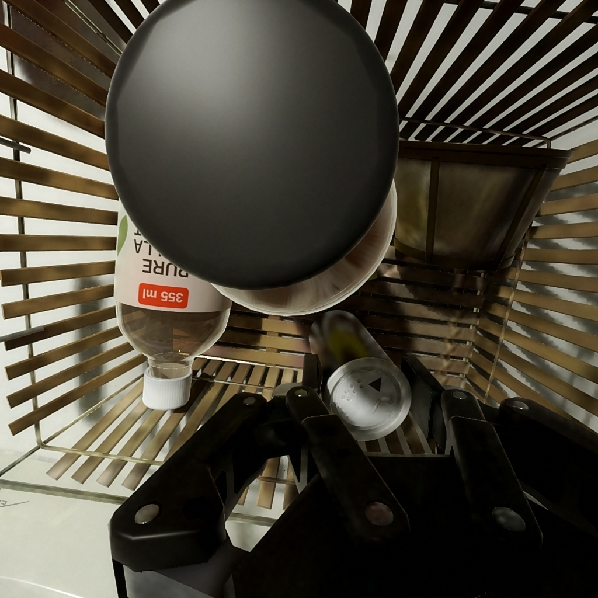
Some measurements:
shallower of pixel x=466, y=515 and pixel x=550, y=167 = pixel x=466, y=515
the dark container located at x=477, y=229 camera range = 14.5 cm
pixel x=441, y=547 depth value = 6.3 cm
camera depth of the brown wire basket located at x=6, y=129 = 13.1 cm
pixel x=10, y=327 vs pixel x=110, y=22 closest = pixel x=110, y=22
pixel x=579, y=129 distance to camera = 20.6 cm
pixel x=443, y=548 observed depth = 6.3 cm
